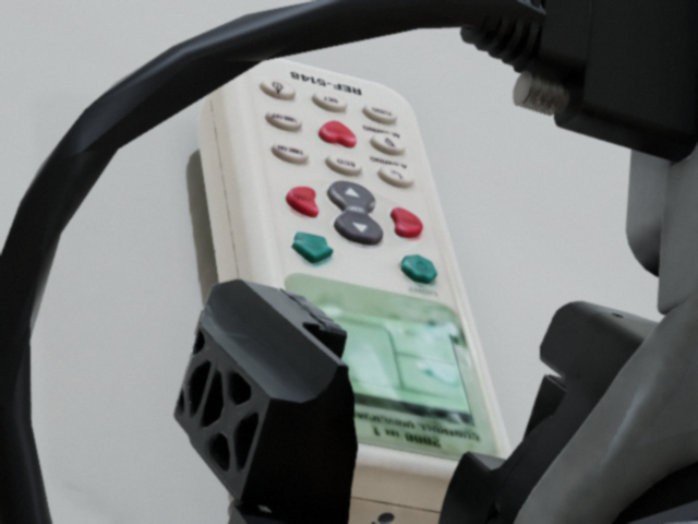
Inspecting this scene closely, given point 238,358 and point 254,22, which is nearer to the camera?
point 254,22

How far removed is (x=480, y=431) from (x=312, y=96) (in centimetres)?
10.4

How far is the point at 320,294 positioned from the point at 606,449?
0.508 ft

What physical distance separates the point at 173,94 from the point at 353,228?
7.61 inches

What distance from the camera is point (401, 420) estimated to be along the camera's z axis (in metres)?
0.373

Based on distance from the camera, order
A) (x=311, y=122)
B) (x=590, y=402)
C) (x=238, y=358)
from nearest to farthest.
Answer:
(x=590, y=402), (x=238, y=358), (x=311, y=122)

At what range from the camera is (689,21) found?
0.824 ft

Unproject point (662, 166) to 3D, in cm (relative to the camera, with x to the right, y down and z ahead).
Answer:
(4.1, -1.2, 25.7)

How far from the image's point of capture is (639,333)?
26.4 cm

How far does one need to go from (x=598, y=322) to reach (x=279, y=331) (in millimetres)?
50

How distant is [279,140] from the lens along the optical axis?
0.430 m

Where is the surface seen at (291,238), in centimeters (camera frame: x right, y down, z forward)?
(-1.2, -0.5, 40.4)

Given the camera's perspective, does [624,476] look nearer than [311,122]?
Yes

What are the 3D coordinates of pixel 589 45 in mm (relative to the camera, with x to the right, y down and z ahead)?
(30, -27, 244)

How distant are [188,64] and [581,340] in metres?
0.079

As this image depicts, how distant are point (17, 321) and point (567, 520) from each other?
7.6 cm

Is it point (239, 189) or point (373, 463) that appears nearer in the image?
point (373, 463)

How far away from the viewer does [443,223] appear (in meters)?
0.430

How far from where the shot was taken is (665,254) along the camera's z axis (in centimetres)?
24.5

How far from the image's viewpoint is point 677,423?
9.56 inches

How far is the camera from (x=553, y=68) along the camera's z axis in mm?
243

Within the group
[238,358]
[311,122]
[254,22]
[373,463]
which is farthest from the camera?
[311,122]

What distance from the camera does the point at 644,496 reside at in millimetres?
245
